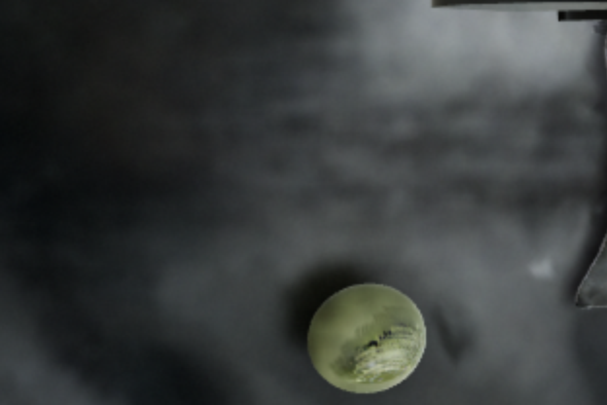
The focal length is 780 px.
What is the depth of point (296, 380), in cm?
13.1
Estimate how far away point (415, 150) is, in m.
0.136
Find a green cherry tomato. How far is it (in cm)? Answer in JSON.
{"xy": [366, 343], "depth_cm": 11.7}
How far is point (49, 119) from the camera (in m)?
0.111
